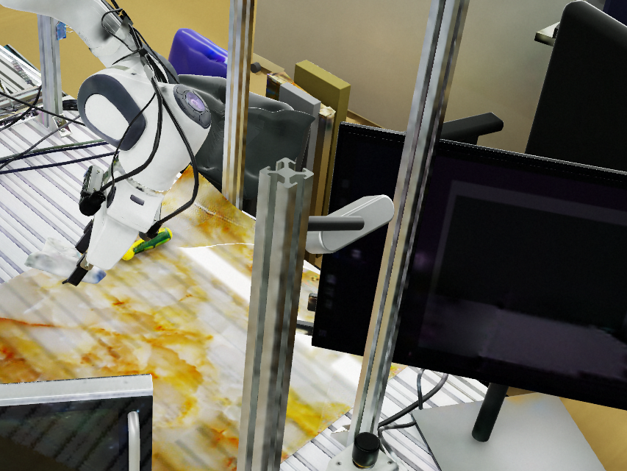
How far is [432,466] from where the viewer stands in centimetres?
152.3

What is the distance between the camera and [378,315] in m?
1.366

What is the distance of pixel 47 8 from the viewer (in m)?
1.417

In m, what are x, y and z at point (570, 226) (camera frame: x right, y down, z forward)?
(0.320, -0.011, 1.273)

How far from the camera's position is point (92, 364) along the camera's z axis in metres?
1.611

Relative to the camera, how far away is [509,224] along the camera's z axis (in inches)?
50.70

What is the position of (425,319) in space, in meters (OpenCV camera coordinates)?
(0.155, 0.116, 1.398)

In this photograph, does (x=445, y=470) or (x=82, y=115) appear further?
(x=445, y=470)

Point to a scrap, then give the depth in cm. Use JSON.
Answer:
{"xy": [49, 260], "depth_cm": 148.3}

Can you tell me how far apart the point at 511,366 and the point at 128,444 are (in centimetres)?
53.4

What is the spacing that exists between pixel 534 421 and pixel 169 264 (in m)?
0.691

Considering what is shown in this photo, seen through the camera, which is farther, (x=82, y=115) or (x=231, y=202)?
(x=231, y=202)

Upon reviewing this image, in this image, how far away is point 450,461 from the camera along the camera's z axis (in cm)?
152.2

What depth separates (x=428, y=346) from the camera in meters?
1.423

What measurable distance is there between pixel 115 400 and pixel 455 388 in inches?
25.71

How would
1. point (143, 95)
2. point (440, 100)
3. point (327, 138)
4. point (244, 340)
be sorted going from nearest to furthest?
point (440, 100) < point (143, 95) < point (244, 340) < point (327, 138)

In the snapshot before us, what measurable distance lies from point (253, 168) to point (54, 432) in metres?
1.213

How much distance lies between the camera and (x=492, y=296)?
4.444 ft
